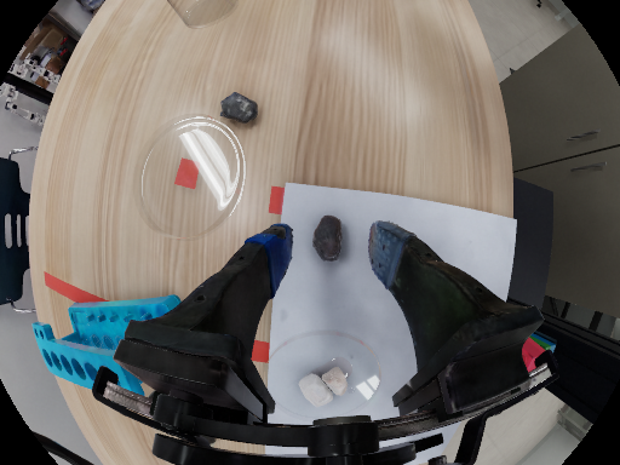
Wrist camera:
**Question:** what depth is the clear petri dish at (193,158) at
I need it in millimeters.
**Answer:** 158 mm.

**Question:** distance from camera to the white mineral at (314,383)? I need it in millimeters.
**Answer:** 147 mm.

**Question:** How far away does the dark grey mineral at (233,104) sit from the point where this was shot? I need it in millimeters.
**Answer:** 145 mm.

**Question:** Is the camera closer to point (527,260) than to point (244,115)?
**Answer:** No.

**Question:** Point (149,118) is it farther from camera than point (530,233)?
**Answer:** No.

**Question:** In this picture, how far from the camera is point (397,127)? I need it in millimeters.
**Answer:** 159 mm.

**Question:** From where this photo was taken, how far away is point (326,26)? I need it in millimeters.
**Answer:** 157 mm.

